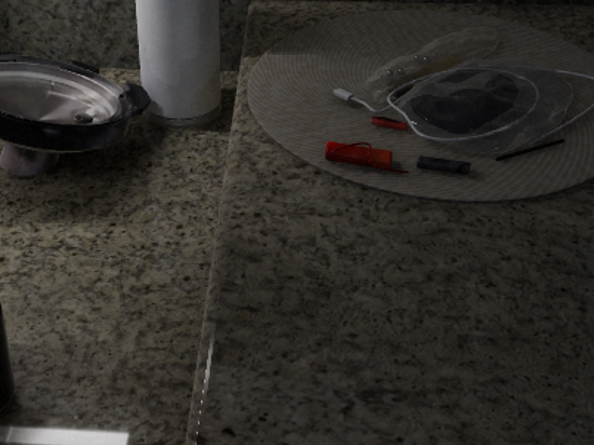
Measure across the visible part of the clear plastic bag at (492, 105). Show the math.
True size ≈ 19.3 cm
Opposite edges: (403, 111), (571, 101)
Size in pixels = √((571 − 403)² + (111 − 101)²) = 168 px
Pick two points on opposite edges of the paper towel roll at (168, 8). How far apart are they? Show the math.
True size ≈ 10.6 cm
Opposite edges: (136, 9), (218, 7)
Size in pixels = √((218 − 136)² + (9 − 7)²) = 82 px
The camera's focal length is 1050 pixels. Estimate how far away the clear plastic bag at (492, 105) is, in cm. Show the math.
Depth = focal length × true size ÷ size in pixels = 1050 × 19.3 ÷ 168 = 120.6 cm
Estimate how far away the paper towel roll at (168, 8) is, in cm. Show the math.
Depth = focal length × true size ÷ size in pixels = 1050 × 10.6 ÷ 82 = 135.7 cm
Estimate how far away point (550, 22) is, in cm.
138.7
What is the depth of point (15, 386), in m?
1.007
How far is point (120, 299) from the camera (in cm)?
111.2
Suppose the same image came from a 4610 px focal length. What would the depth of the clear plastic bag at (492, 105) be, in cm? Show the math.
Depth = focal length × true size ÷ size in pixels = 4610 × 19.3 ÷ 168 = 529.6 cm
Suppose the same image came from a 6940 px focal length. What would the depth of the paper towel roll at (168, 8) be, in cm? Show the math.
Depth = focal length × true size ÷ size in pixels = 6940 × 10.6 ÷ 82 = 897.1 cm
